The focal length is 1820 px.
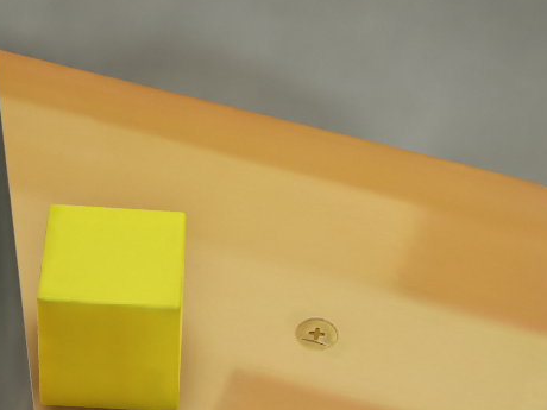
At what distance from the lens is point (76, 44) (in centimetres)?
135.1

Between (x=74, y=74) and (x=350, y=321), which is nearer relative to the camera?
(x=350, y=321)

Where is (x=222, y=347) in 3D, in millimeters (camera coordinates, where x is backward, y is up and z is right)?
(-387, -30, -11)

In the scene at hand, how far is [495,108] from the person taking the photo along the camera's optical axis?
52.01 inches

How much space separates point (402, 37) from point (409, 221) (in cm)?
96.8

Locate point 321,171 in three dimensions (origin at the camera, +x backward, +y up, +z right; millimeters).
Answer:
(-427, 8, 11)

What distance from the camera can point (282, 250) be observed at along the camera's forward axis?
16.09 inches

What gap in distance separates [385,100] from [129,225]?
96.3 centimetres

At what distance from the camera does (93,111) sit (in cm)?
43.9

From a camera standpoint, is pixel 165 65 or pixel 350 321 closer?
pixel 350 321

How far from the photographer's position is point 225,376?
1.252 ft

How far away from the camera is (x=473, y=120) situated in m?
1.311

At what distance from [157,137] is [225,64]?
2.997ft

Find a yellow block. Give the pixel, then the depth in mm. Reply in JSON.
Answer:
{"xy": [108, 270], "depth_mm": 360}

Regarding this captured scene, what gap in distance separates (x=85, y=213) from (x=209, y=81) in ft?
3.157

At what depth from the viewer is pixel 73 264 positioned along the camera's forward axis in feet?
1.182

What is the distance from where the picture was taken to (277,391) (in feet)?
1.245

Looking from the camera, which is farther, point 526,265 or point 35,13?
point 35,13
